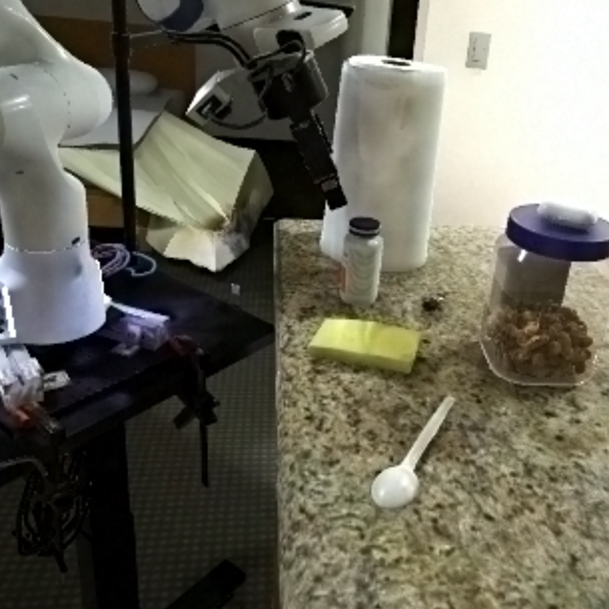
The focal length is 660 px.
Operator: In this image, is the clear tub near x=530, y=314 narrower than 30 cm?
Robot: Yes
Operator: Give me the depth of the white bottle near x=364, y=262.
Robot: 80.6 cm
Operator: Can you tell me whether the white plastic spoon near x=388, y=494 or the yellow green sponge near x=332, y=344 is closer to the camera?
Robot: The white plastic spoon
